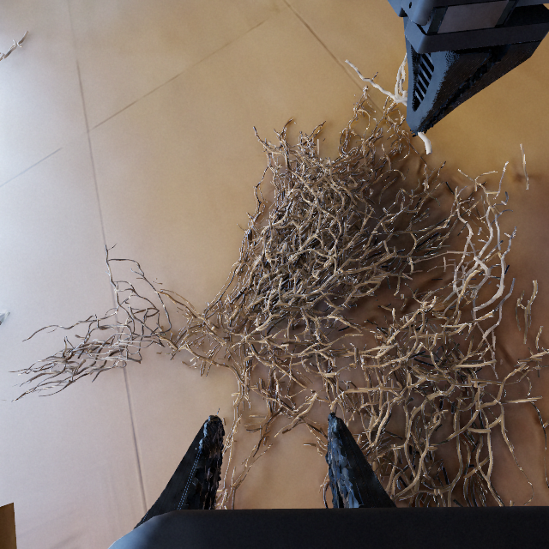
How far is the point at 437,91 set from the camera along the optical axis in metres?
0.19

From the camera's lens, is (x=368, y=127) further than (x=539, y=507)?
Yes

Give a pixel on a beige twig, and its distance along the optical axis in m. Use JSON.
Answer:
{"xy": [397, 98], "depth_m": 0.248}

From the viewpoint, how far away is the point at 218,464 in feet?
0.37

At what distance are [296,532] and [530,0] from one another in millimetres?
227

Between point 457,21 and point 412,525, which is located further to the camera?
point 457,21

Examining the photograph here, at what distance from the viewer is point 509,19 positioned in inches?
6.07

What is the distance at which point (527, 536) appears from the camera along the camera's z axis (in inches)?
0.59

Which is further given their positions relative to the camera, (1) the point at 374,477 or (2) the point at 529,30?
(2) the point at 529,30

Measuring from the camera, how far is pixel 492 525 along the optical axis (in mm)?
16

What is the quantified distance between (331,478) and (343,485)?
0.02 meters

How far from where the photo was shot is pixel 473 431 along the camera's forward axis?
35.1 cm

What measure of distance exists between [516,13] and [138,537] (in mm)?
237

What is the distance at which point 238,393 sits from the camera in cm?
44.3

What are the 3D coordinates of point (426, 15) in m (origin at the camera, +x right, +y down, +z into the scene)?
(0.068, -0.116, 0.141)

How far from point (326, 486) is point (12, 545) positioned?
28.3 cm

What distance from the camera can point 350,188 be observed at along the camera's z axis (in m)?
0.45

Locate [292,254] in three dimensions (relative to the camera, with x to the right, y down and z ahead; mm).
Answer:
(25, -29, 453)
